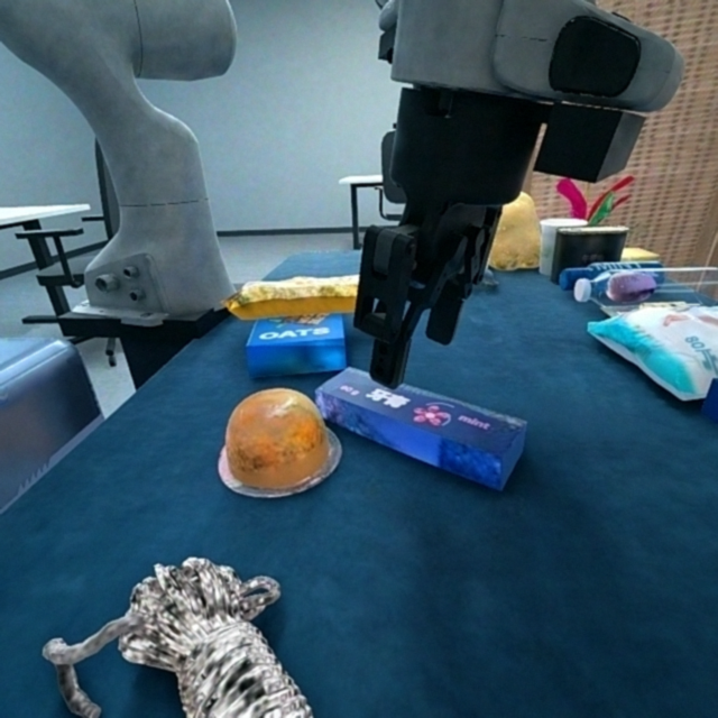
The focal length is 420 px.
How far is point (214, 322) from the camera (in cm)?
57.9
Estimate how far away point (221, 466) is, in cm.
30.9
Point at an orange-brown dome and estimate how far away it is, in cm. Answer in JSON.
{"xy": [261, 441], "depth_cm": 27.8}
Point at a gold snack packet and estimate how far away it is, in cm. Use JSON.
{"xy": [246, 301], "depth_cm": 47.9}
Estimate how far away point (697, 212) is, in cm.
94.6
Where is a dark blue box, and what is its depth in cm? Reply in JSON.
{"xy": [348, 398], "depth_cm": 33.8}
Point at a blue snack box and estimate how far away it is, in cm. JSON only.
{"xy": [276, 342], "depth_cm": 42.6}
